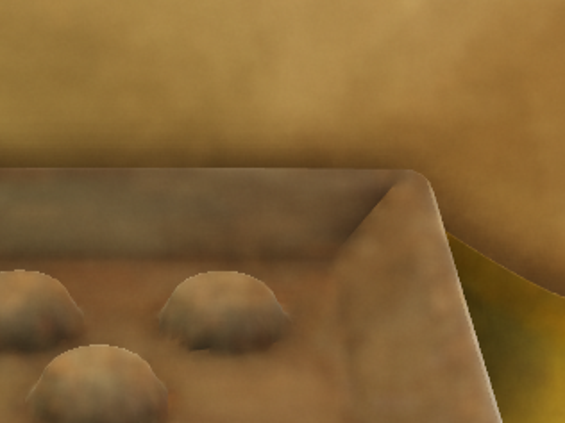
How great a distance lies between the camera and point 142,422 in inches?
4.39

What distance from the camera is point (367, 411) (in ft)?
0.37

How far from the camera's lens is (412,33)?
148mm

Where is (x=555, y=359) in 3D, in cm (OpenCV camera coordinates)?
(1.8, 1.0, 14.0)

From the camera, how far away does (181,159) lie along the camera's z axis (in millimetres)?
148

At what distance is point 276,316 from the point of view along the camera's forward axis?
123 millimetres

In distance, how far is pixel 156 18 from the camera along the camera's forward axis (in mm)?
146

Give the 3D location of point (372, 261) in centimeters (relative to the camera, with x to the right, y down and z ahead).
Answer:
(0.6, 0.3, 12.8)

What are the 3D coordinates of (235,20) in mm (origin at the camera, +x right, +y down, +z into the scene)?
(-3, -14, 147)

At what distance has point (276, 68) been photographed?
148mm

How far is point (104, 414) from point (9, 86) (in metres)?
0.04

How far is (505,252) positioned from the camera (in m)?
0.15

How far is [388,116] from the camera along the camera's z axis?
0.15 meters
